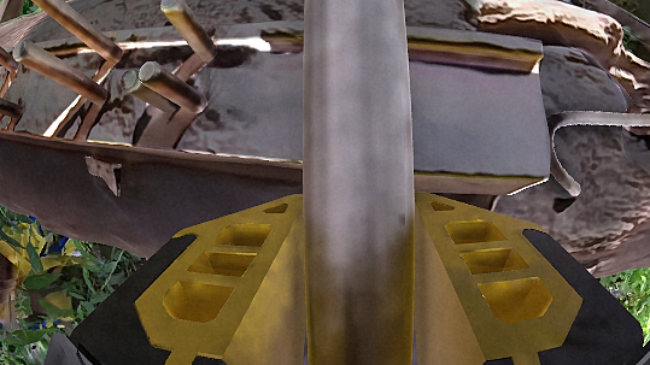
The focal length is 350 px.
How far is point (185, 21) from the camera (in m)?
0.11
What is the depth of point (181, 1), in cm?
10.8
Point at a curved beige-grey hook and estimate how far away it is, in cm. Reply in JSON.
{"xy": [607, 119], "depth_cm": 16.7}
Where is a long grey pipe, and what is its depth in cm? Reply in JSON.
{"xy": [345, 289], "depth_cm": 7.0}
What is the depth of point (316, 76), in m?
0.08
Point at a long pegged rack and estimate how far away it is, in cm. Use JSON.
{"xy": [154, 88], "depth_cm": 10.6}
